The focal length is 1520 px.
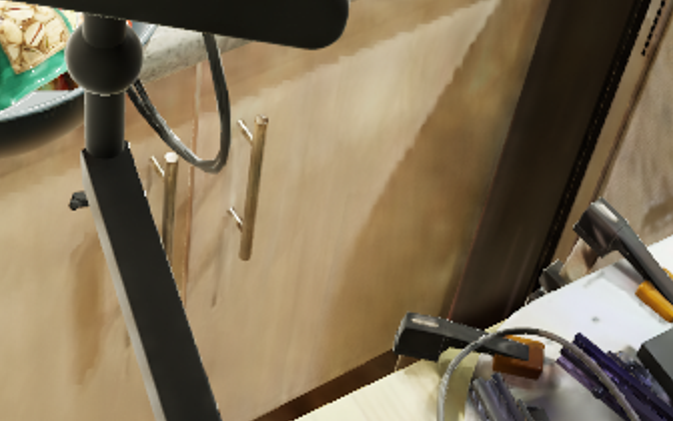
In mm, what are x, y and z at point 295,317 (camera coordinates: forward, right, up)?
(1687, -46, -119)

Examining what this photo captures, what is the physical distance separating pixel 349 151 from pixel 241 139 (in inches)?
6.34

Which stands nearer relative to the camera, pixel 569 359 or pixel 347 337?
pixel 569 359

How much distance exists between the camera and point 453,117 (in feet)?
5.095

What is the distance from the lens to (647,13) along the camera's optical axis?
1381mm

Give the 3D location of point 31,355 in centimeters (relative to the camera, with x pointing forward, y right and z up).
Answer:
(142.1, -28.7, -13.7)

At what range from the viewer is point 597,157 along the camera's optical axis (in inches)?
60.45

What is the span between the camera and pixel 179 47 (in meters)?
1.154

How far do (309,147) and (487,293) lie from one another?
0.488 m

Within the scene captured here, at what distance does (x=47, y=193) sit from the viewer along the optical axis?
1.245 metres

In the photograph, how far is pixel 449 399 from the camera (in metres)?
1.005

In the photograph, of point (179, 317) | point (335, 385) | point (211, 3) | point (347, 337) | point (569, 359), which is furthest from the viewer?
point (335, 385)

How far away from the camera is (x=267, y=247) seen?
1530 mm

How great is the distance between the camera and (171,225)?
1320 millimetres

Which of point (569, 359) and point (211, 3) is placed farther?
point (569, 359)

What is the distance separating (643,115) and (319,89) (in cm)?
33.7

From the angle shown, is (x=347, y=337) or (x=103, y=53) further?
(x=347, y=337)

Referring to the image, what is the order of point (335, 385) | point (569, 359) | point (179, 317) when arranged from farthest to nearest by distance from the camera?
point (335, 385)
point (569, 359)
point (179, 317)

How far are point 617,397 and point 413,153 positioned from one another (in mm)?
639

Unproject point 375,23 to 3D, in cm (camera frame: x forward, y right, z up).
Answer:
(134.0, 3.4, 16.5)

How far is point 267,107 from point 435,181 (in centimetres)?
34.7

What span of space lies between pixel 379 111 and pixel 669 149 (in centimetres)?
33.3

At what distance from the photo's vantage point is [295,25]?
530 millimetres
